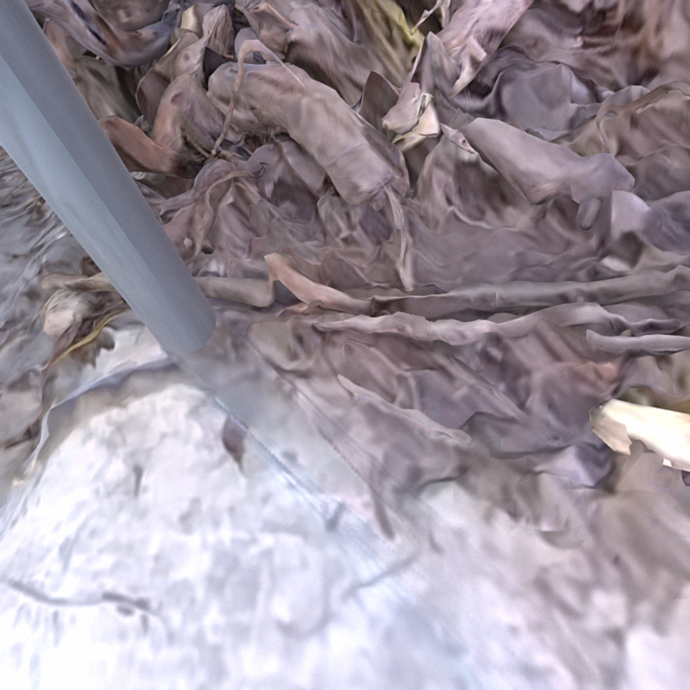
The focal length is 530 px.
The Euclidean distance from the grey pipe seen at (176, 306) to the short thick plant debris seen at (321, 116) measures 18.6 centimetres.
The distance from the camera to the dry husk seen at (620, 420) is 27.3 centimetres.
From the lens, the short thick plant debris seen at (321, 116) is about 40.5 centimetres away.
